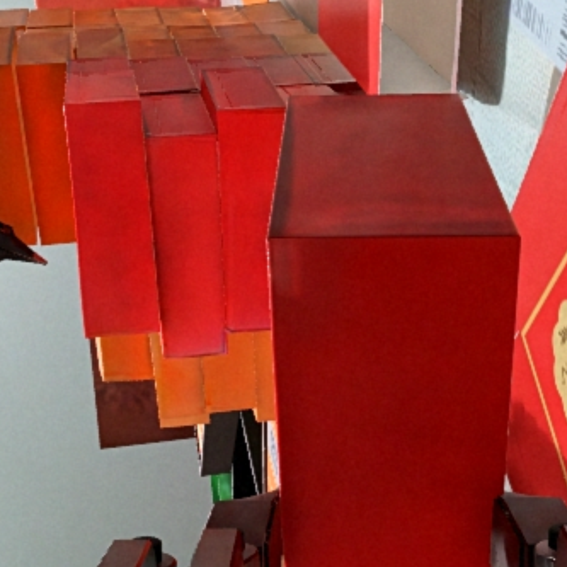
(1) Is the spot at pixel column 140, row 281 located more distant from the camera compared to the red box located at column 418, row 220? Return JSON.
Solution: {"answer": true}
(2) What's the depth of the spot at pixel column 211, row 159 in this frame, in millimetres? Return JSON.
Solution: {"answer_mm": 657}
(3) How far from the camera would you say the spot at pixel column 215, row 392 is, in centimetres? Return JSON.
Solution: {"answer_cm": 96.9}
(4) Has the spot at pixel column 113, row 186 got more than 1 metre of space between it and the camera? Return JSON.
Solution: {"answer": false}
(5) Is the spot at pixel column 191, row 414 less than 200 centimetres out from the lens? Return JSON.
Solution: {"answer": true}
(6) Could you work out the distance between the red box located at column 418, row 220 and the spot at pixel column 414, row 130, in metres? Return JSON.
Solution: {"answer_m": 0.057}
